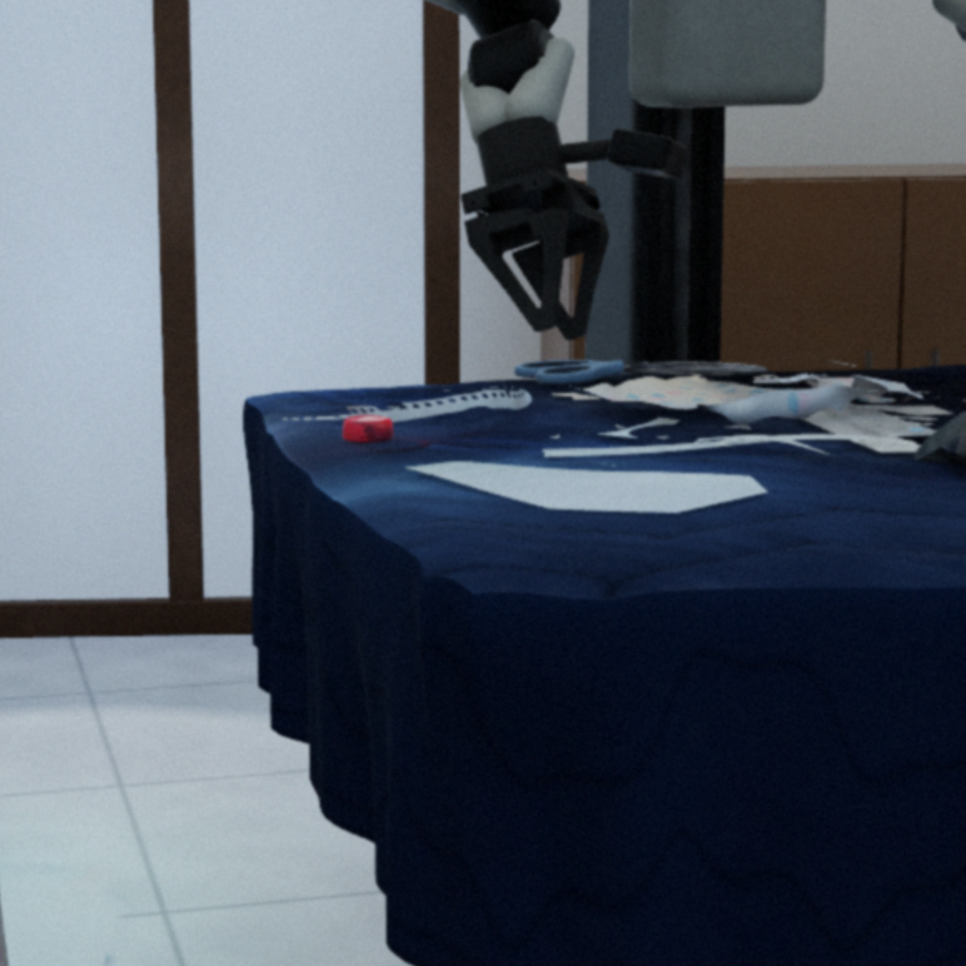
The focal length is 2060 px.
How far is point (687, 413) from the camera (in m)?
1.583
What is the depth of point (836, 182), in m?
3.087
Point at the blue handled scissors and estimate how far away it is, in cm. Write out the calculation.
Location: (577, 373)
Edges: (515, 372), (767, 372)
Size in the image = 767 − 515 = 252 px
Physical size ≈ 22.0 cm
Distance from the camera = focal length × physical size / size in the image = 2060 × 22.0 / 252 = 179.8 cm
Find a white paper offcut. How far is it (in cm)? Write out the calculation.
Location: (580, 485)
Edges: (454, 482), (747, 497)
Size in the image = √((747 − 454)² + (497 − 482)²) = 293 px
Physical size ≈ 18.3 cm
Distance from the camera = focal length × physical size / size in the image = 2060 × 18.3 / 293 = 128.7 cm
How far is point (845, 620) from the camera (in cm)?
107.4
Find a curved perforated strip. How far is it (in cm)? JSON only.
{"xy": [518, 403], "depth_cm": 161.0}
